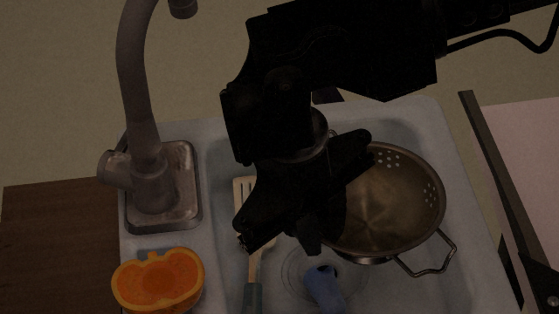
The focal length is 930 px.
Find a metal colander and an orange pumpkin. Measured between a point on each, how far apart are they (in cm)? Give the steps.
Metal colander: at (403, 225), depth ≈ 63.3 cm
Orange pumpkin: at (147, 281), depth ≈ 62.2 cm
Offset in the image plane ≈ 17.7 cm
Depth offset = 63.3 - 62.2 = 1.1 cm
Total distance = √(offset in the image plane² + depth offset²) = √(17.7² + 1.1²) = 17.7 cm
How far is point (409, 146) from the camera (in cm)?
77.1
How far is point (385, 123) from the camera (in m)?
0.770
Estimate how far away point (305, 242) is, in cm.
57.7
